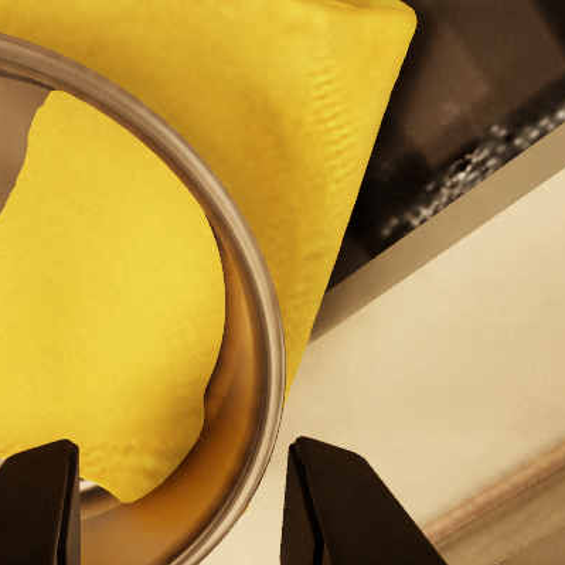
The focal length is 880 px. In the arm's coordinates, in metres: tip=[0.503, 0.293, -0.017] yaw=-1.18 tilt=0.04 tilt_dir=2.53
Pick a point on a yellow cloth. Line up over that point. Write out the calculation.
Yellow cloth: pixel (95, 244)
Where the gripper would land: (187, 433)
Gap right in the image ≈ -0.015 m
Gap up in the image ≈ 0.033 m
Image right, in the arm's axes = (cos(yaw), sin(yaw)) = (cos(-1.18), sin(-1.18)) = (0.381, -0.925)
Image up, in the arm's axes = (-sin(yaw), cos(yaw)) = (0.925, 0.381)
Move = gap right · image right + gap up · image up = -0.015 · (0.381, -0.925) + 0.033 · (0.925, 0.381) = (0.025, 0.026) m
Target = tip + move = (0.503, 0.293) + (0.025, 0.026) = (0.528, 0.319) m
Length of the move = √(0.025² + 0.026²) = 0.036 m
Lined up to begin with (within 0.02 m)? 0.036 ≥ 0.02, so no
